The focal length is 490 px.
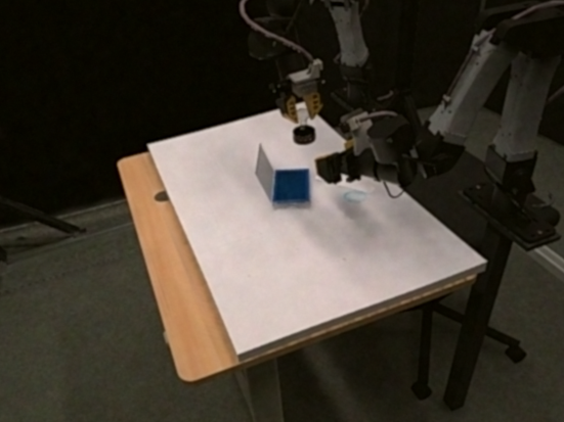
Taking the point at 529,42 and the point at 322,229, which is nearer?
the point at 529,42

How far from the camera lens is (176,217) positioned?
115.1 cm

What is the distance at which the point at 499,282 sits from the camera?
1.160m

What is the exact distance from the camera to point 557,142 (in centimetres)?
257.2

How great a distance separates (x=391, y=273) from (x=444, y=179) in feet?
2.110

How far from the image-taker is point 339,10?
4.114ft

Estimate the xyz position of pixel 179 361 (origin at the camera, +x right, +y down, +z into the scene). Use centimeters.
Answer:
(-17.4, 25.6, 82.2)

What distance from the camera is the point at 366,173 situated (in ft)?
3.164

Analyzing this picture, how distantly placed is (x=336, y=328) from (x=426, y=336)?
820mm

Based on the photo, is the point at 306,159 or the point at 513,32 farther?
the point at 306,159

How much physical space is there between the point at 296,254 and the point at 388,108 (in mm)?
1702

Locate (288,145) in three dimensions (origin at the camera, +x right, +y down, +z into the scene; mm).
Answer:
(16, -177, 1346)

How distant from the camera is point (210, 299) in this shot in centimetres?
93.2

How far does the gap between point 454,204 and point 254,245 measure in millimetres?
644

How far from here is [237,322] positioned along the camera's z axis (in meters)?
0.857

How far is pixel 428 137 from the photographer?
0.908m

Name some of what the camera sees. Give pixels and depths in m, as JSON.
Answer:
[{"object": "black stamp", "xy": [302, 133], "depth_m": 1.123}]

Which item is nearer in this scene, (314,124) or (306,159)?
(306,159)
